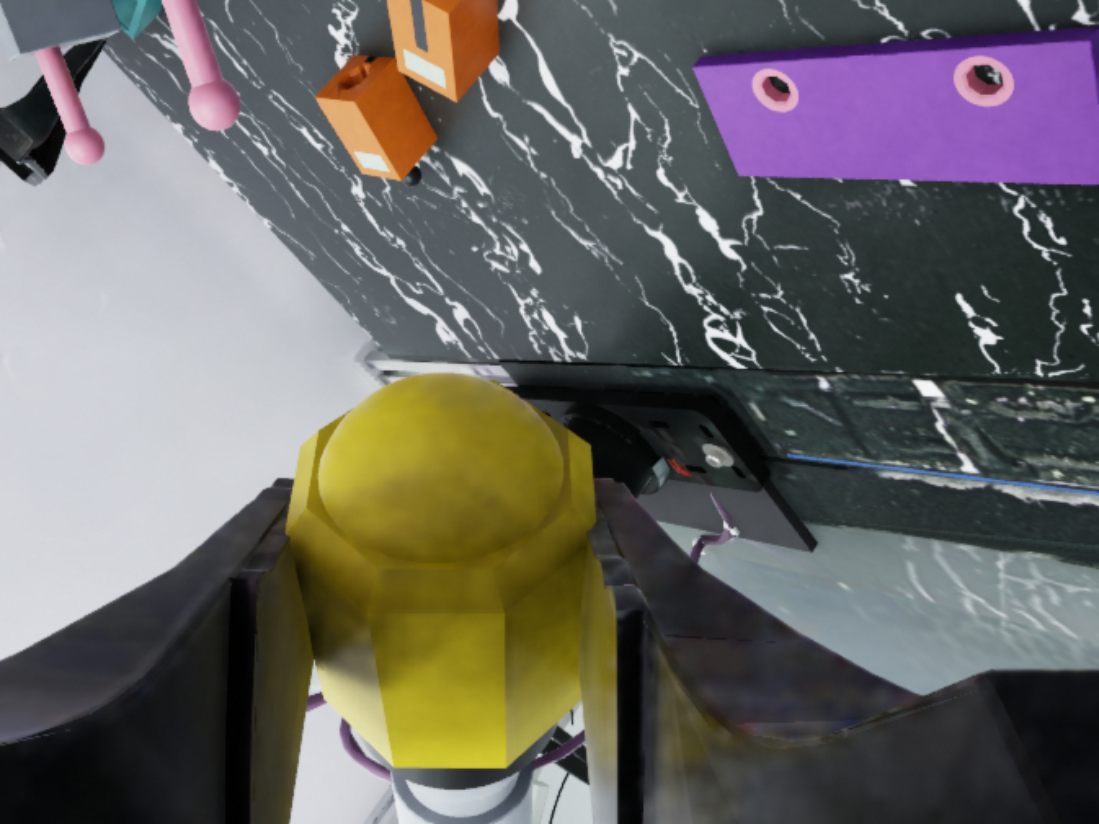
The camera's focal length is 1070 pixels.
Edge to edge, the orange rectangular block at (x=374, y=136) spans 4 centimetres.
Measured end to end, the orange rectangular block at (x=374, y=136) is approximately 6 centimetres.
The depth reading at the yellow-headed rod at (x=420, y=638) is 12 centimetres.
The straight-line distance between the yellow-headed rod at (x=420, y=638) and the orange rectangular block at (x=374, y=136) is 42 centimetres.
